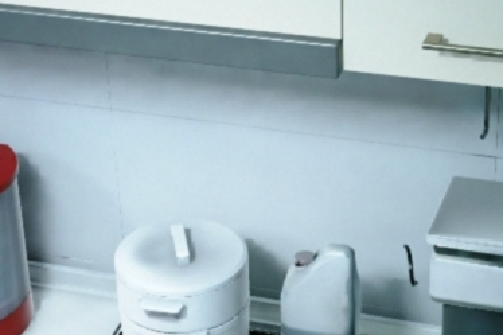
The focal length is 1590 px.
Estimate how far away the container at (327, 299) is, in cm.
227.4
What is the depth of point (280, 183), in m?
2.387
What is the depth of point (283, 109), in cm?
231.7
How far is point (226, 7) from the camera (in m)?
1.919
